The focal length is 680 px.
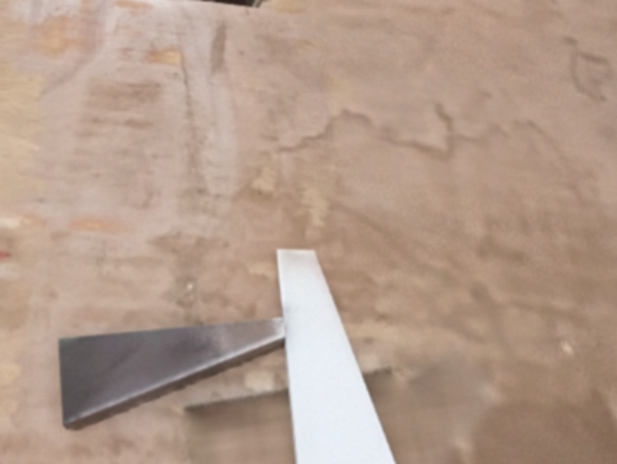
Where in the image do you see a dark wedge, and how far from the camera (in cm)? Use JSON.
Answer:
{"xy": [142, 367], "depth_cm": 35.4}

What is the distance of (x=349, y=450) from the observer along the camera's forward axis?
0.367 m

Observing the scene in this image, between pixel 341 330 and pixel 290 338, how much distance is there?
3.0 cm

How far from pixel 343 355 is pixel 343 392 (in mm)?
21

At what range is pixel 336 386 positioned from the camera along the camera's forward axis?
0.380 metres

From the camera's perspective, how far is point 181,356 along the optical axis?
360 millimetres

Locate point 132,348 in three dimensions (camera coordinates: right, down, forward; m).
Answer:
(-0.092, 0.061, 0.357)

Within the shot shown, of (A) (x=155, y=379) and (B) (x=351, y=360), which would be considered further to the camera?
(B) (x=351, y=360)

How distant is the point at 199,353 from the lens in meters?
0.362

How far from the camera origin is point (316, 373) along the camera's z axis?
38.0 cm

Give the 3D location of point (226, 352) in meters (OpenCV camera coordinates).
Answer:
(-0.044, 0.065, 0.365)

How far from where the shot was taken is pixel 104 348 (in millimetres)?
354

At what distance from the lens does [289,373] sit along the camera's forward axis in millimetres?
378

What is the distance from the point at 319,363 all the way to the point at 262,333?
38mm

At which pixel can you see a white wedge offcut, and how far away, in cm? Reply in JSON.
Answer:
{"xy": [320, 365], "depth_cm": 38.3}

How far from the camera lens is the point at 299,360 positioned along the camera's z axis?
38.1cm

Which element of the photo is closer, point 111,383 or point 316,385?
point 111,383

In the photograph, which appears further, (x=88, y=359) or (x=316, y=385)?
(x=316, y=385)

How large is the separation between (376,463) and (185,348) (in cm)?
11.9
